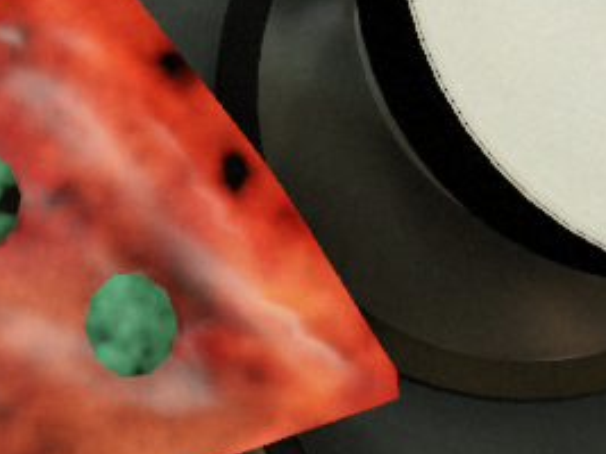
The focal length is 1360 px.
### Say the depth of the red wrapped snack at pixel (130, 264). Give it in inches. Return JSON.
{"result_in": 6.8}

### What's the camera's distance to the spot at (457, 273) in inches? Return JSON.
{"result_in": 10.0}

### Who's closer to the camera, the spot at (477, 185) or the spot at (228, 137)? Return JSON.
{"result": "spot at (228, 137)"}

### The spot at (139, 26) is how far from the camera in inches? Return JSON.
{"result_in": 7.0}

